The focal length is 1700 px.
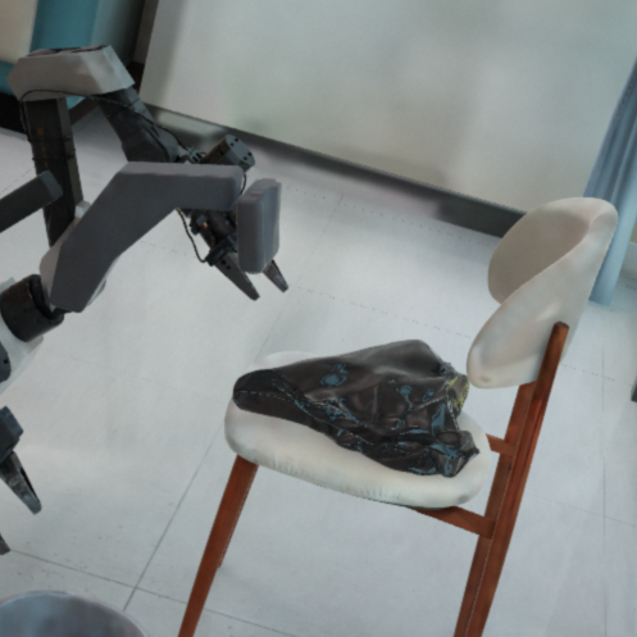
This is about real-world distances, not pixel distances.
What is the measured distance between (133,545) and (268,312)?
124.6 centimetres

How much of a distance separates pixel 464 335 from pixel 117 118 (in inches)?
80.73

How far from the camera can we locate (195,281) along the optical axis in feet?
13.566

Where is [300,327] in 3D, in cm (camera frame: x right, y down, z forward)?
(-4.2, 2.1, 402.7)

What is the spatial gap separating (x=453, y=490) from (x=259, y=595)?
0.563 m

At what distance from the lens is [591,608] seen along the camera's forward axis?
310.7 centimetres

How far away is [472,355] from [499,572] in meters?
0.358

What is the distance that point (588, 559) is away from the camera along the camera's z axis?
3286mm

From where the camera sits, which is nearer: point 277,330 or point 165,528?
point 165,528

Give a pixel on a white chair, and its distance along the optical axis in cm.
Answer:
[553,289], 226.4 cm

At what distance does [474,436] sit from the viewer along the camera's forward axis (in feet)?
8.529

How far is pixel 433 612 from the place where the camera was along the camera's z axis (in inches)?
116.19

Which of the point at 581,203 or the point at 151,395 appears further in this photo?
the point at 151,395

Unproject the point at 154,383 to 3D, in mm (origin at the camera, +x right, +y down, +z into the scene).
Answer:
(-340, 136, 3531)

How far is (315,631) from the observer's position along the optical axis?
110.10 inches

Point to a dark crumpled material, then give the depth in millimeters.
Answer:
(380,417), 2473 millimeters

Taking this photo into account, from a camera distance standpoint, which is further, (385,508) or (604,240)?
(385,508)

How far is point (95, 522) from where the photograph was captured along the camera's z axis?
2.944 metres

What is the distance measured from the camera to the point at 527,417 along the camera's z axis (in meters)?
2.355
